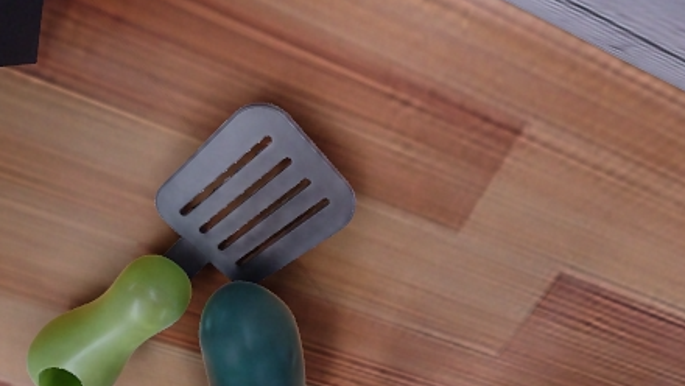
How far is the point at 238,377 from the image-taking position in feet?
0.255

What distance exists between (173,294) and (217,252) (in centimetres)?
1.4

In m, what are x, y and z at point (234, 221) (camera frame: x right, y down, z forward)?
(-0.025, 0.007, 0.087)

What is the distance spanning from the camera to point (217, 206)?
8.5cm

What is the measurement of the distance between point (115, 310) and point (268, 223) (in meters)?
0.038

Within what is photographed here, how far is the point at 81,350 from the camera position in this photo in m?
0.079

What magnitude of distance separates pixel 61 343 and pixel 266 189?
0.058m

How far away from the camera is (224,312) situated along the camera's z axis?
7.8 cm

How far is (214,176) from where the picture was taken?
0.082 m

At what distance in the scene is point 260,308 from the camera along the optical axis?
81mm

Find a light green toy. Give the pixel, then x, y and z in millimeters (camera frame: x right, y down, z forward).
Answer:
(145, 302), at (-42, 23, 78)

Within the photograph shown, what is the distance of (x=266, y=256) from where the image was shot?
91 millimetres

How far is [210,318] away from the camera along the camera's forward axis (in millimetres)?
78

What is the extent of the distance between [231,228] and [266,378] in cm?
3.4

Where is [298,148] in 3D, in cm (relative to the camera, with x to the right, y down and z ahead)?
(-0.9, -0.9, 7.9)
